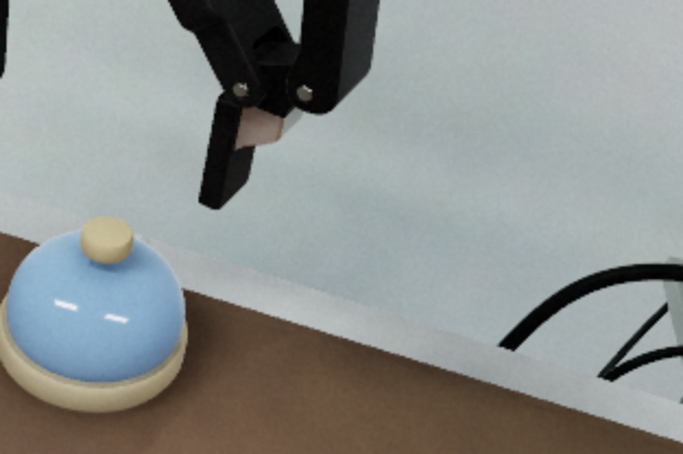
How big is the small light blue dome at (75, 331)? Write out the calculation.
Physical size ≈ 6.4 cm
Edges: (4, 367), (178, 280)
Apparent size = √((178 − 4)² + (367 − 280)²) = 195 px
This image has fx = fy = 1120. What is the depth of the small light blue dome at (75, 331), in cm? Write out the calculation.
Depth = focal length × physical size / apparent size = 1120 × 6.4 / 195 = 36.8 cm
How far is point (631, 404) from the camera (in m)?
0.437
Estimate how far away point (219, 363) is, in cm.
39.7
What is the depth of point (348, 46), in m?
0.284
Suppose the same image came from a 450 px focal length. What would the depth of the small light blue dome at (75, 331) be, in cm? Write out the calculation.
Depth = focal length × physical size / apparent size = 450 × 6.4 / 195 = 14.8 cm
